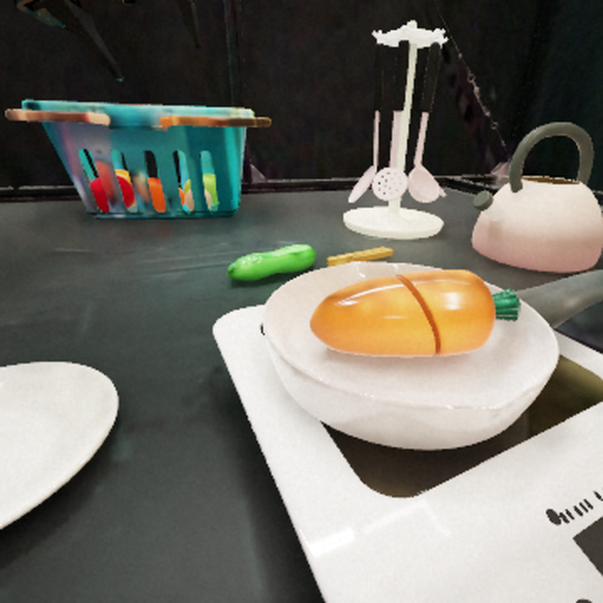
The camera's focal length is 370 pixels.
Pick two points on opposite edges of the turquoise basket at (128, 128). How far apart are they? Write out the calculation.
Real size ~ 13.5 cm
Edges: (134, 219), (138, 104)
Size in pixels = sqrt((138 - 134)**2 + (219 - 104)**2) = 115 px
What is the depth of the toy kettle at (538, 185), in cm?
33.4
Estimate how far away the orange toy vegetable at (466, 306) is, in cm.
14.1
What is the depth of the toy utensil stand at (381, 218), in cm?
48.8
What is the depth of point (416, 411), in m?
0.099
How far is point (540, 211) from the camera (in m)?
0.337
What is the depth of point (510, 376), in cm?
13.9
